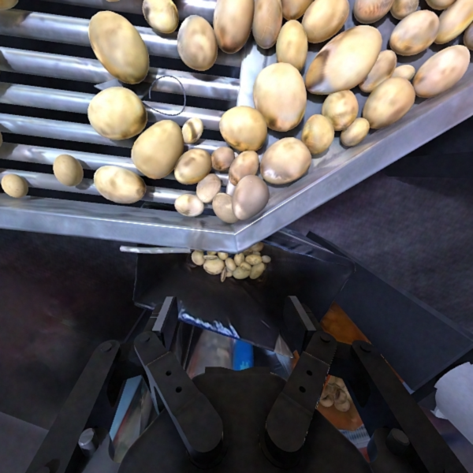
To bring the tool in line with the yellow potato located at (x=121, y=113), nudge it left.
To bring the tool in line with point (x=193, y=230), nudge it left.
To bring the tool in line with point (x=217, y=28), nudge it left.
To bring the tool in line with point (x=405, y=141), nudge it right.
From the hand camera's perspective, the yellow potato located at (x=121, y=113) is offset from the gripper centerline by 15.0 cm up.
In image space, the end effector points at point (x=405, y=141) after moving up.
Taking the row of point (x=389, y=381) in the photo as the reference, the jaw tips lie above it.
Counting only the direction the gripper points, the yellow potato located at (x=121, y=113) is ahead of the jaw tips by 9.9 cm.
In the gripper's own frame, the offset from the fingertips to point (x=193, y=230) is 3.9 cm left, 3.6 cm up and 8.2 cm forward.
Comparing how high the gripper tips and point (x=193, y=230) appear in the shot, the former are lower.
